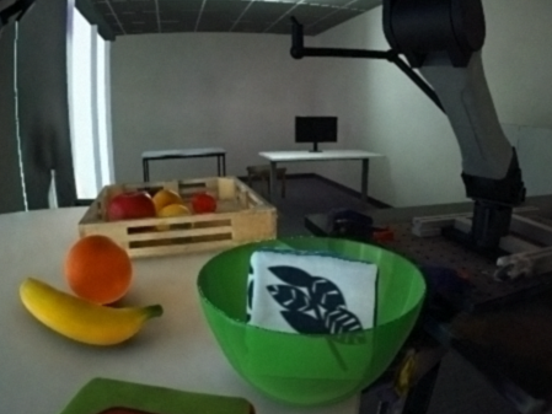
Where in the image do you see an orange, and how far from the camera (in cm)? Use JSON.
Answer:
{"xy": [90, 268], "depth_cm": 33.4}

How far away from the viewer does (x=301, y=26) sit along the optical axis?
0.83 meters

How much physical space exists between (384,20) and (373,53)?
0.63 meters

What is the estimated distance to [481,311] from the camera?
14.72 inches

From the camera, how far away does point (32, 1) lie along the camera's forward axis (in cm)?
11.9

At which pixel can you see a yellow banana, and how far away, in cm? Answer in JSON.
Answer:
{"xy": [90, 317], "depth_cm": 28.3}

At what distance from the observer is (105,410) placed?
0.405ft

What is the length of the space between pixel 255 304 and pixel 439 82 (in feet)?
1.00

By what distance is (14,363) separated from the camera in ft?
0.83

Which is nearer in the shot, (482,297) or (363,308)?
(363,308)

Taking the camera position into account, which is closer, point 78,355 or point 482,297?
point 78,355

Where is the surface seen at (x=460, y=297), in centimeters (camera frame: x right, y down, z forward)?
(20.9, 10.3, 38.9)

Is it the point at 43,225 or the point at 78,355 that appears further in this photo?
the point at 43,225

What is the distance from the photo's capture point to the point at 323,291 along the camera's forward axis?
222 millimetres

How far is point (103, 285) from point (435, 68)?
0.40m

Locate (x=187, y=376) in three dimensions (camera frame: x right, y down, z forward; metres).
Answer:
(-0.067, 0.130, 0.266)

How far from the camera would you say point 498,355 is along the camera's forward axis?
0.30m

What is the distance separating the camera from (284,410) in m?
0.23
